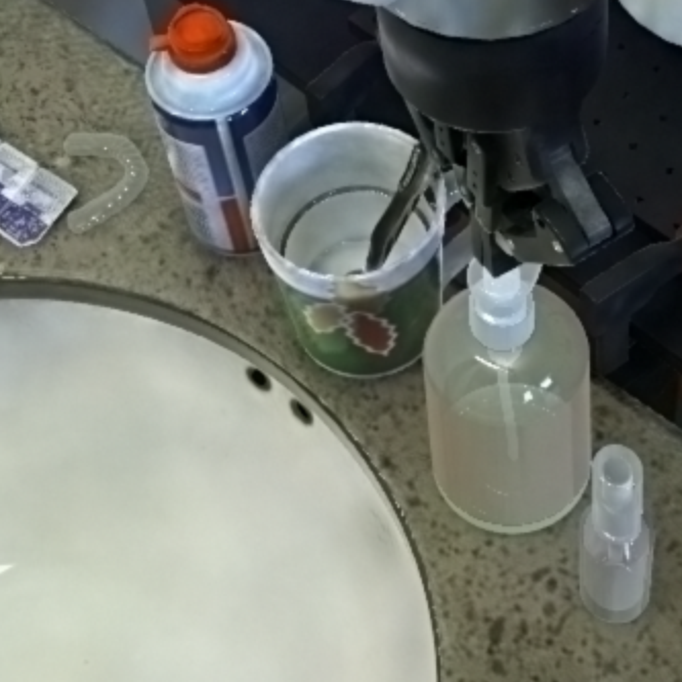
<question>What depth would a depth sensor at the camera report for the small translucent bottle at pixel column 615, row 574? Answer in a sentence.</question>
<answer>The depth is 28.9 inches.</answer>
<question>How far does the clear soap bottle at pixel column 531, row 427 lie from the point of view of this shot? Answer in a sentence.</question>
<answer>It's about 28.4 inches away.</answer>
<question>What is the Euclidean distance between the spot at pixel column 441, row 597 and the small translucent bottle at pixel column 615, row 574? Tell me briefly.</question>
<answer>Straight line: 3.9 inches.</answer>
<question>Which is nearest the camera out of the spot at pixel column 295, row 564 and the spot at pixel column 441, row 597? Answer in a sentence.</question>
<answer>I'd say the spot at pixel column 441, row 597.</answer>
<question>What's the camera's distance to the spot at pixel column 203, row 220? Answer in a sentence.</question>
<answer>It's roughly 35.0 inches from the lens.</answer>
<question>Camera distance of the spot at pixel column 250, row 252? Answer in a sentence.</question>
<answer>Its depth is about 35.7 inches.</answer>
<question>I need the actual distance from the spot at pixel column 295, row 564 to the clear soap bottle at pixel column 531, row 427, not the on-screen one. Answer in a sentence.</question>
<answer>It comes to 9.8 inches.</answer>
